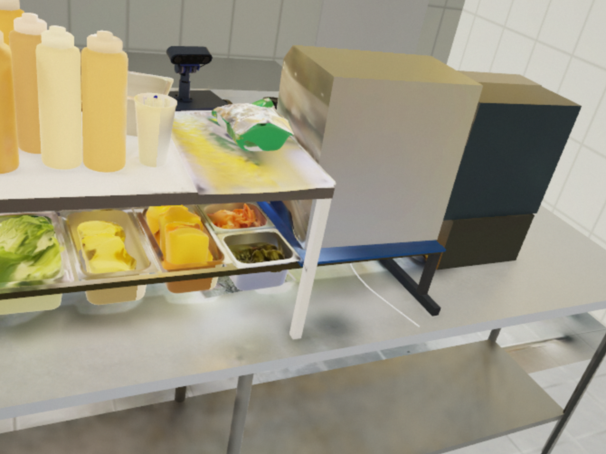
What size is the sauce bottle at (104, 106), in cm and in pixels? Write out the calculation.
True span ≈ 24.5 cm
Edge pixels: (104, 53), (104, 172)
Span in pixels = 172 - 53 = 119 px
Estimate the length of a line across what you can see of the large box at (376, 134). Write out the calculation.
True span ≈ 52.4 cm
Edge pixels: (368, 244), (383, 52)
Span in pixels = sqrt((383 - 368)^2 + (244 - 52)^2) = 193 px
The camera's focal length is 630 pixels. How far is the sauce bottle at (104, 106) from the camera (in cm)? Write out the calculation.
Depth = focal length * true span / span in pixels = 630 * 24.5 / 119 = 129.7 cm
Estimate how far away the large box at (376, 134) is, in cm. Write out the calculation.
Depth = focal length * true span / span in pixels = 630 * 52.4 / 193 = 171.0 cm
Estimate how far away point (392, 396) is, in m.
2.62
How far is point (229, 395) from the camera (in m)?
2.45
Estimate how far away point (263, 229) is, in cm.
176.7
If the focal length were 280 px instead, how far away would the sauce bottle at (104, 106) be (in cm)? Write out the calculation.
Depth = focal length * true span / span in pixels = 280 * 24.5 / 119 = 57.6 cm
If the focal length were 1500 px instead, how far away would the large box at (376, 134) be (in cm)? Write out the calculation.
Depth = focal length * true span / span in pixels = 1500 * 52.4 / 193 = 407.3 cm
